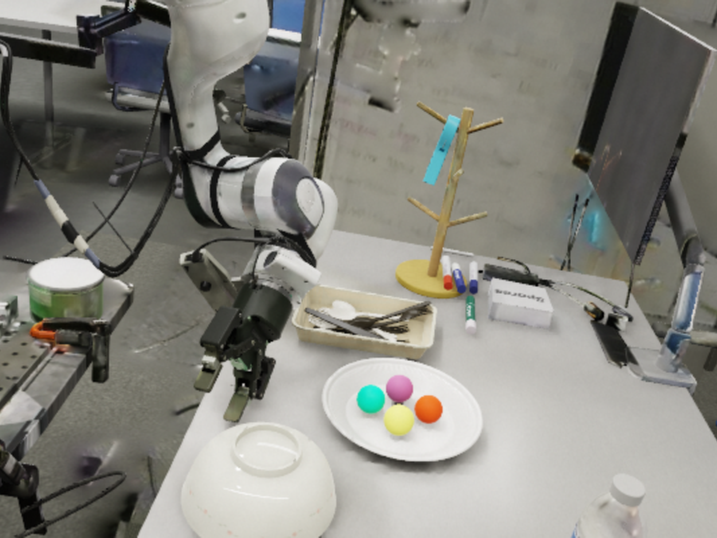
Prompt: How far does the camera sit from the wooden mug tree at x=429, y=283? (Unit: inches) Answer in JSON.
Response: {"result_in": 53.7}

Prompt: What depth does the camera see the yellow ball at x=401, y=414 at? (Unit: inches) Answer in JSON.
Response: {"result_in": 36.9}

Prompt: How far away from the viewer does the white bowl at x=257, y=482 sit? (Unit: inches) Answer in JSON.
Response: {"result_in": 29.7}

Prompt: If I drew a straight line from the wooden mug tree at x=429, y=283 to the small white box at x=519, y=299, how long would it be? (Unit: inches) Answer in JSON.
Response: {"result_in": 6.8}

